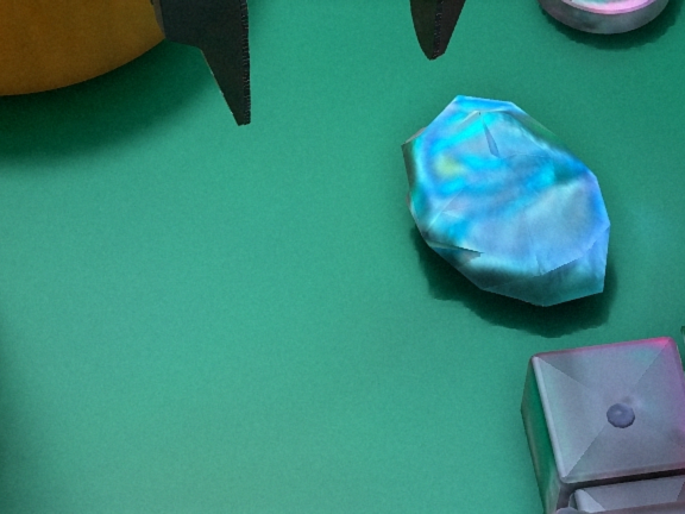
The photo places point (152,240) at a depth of 63.3 cm.
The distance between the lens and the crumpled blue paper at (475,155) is 62.3 cm.
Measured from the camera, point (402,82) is 65.9 cm away.
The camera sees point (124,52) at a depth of 65.5 cm.
